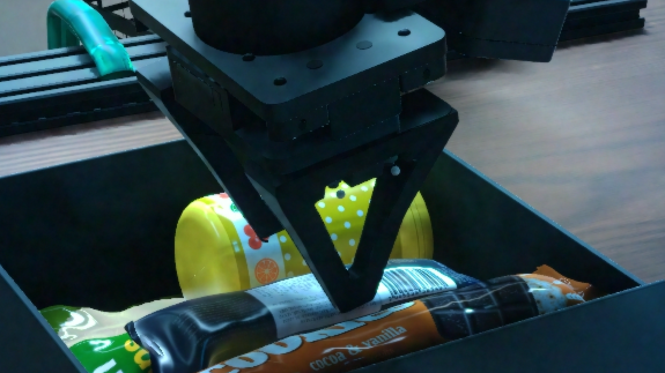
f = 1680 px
| the spot at (530, 323) depth | 542 millimeters |
| the spot at (282, 65) camera distance | 512 millimeters |
| the spot at (316, 306)/the spot at (334, 92) closer to camera | The spot at (334, 92) |
| camera range to the spot at (267, 333) | 571 millimeters |
